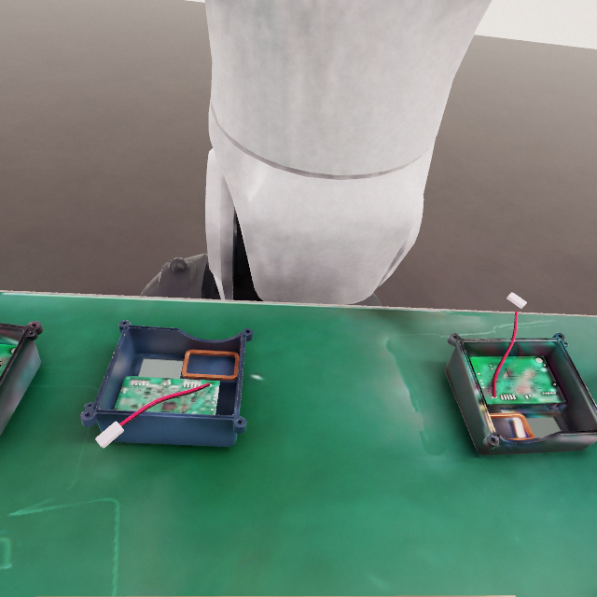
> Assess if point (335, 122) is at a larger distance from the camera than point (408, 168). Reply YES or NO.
NO
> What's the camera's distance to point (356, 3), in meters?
Approximately 0.296 metres.
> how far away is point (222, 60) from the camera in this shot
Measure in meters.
Estimated at 0.368 metres.
